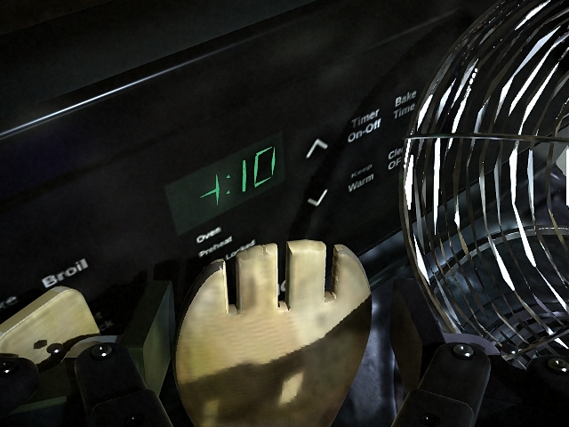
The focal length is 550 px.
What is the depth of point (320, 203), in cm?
24.2
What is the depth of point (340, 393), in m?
0.186
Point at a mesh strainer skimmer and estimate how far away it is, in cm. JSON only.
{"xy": [437, 72], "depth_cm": 19.0}
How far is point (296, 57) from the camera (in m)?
0.182
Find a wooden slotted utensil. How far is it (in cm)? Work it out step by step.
Position in the image: (216, 362)
Edge pixels: (174, 333), (369, 333)
Size in the image = 369 − 174 = 195 px
Physical size ≈ 6.0 cm
Depth = focal length × physical size ÷ size in the image = 550 × 6.0 ÷ 195 = 16.9 cm
